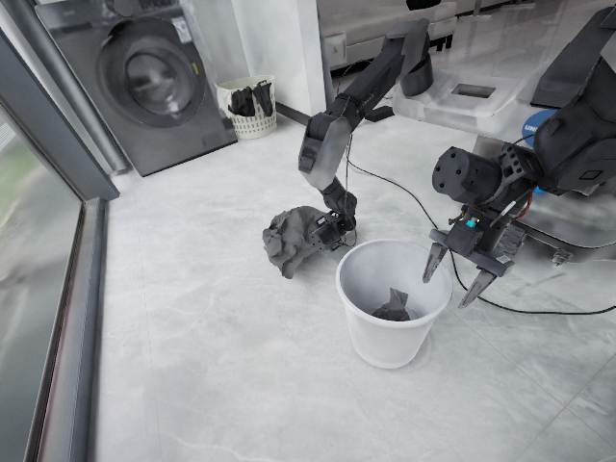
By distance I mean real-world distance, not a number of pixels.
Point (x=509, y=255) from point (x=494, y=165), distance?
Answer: 56.5cm.
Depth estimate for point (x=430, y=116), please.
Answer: 69.5cm.
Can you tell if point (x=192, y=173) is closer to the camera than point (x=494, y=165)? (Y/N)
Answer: N.
